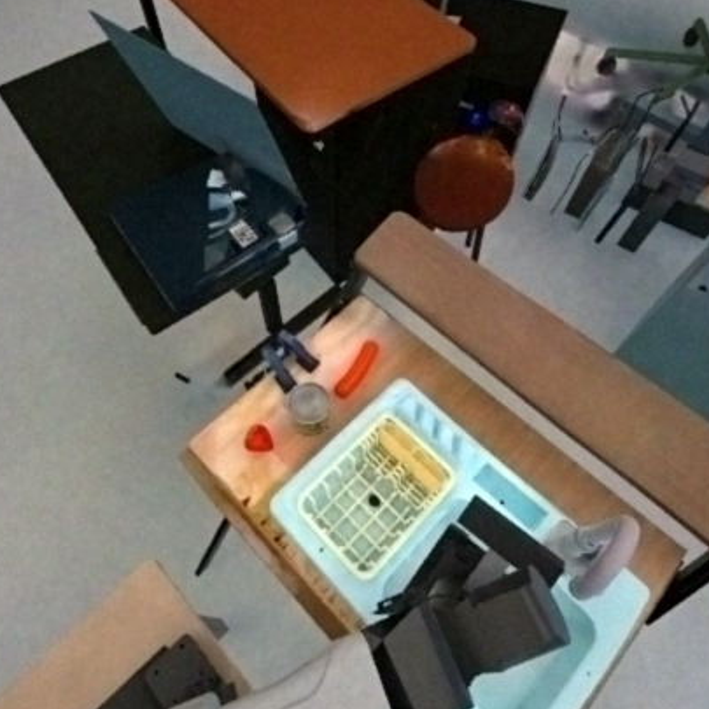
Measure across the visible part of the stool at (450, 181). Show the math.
Real size ≈ 26.2 cm
Opposite edges: (418, 164), (504, 210)
Apparent size = √((504 − 418)² + (210 − 164)²) = 98 px
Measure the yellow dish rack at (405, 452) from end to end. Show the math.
Real size ≈ 18.1 cm
Opposite edges: (325, 545), (426, 444)
Apparent size = √((426 − 325)² + (545 − 444)²) = 143 px
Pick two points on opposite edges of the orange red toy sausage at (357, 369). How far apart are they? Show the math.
Real size ≈ 10.7 cm
Opposite edges: (339, 397), (376, 342)
Apparent size = √((376 − 339)² + (397 − 342)²) = 66 px
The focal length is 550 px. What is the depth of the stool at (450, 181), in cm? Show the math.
Distance = focal length × real size / apparent size = 550 × 26.2 / 98 = 147.0 cm
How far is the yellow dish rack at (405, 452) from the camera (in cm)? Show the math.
Distance = focal length × real size / apparent size = 550 × 18.1 / 143 = 69.6 cm
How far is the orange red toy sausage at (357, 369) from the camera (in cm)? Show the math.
Distance = focal length × real size / apparent size = 550 × 10.7 / 66 = 89.2 cm
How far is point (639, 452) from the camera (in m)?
0.708
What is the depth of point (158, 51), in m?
0.965
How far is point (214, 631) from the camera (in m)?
1.212
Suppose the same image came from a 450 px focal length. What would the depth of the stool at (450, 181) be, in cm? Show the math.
Distance = focal length × real size / apparent size = 450 × 26.2 / 98 = 120.3 cm
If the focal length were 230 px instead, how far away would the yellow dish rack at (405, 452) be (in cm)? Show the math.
Distance = focal length × real size / apparent size = 230 × 18.1 / 143 = 29.1 cm
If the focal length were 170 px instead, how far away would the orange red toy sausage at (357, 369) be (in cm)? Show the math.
Distance = focal length × real size / apparent size = 170 × 10.7 / 66 = 27.6 cm
